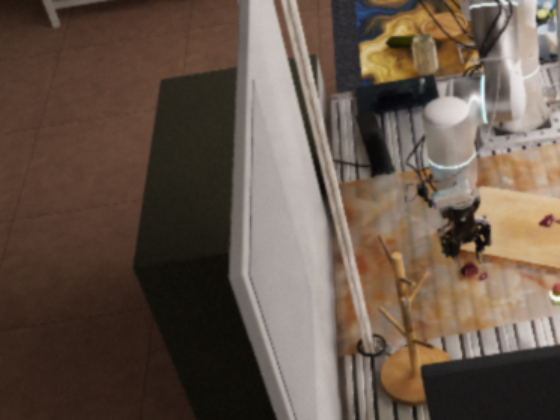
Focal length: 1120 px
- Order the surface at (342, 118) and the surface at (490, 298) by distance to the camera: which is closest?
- The surface at (490, 298).
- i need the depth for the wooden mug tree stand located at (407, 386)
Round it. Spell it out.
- Two hundred thirty-two centimetres.
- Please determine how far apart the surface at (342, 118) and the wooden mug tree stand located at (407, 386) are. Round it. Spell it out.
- One hundred three centimetres.
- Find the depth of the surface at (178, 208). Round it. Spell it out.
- Three hundred eight centimetres.
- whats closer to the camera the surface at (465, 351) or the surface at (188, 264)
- The surface at (465, 351).
